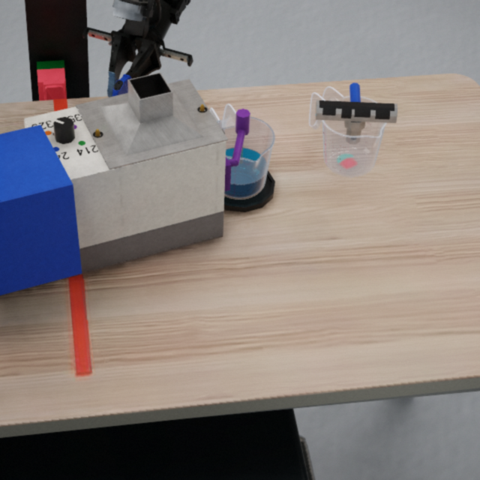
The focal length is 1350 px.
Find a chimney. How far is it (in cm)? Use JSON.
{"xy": [175, 120], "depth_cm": 170.1}
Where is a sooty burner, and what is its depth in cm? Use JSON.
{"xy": [346, 112], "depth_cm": 186.0}
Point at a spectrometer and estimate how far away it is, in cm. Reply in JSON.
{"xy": [58, 241], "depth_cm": 157.0}
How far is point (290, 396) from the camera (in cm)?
163.1
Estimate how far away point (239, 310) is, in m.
1.728
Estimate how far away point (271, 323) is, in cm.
171.3
